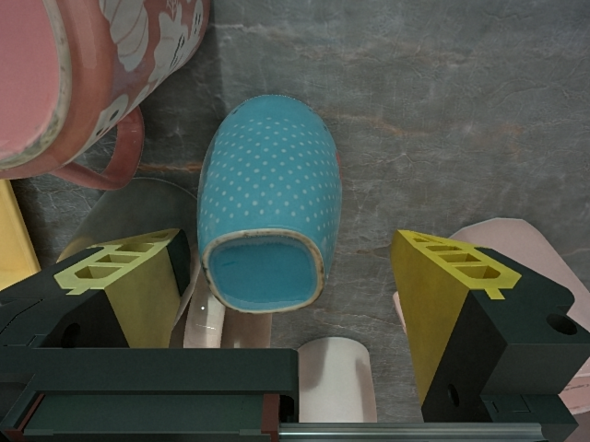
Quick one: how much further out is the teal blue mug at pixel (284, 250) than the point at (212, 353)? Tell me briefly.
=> It's 0.065 meters farther away.
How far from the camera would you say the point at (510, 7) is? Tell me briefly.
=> Looks like 0.165 meters.
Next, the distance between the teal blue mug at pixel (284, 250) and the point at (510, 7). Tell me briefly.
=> Approximately 0.166 meters.
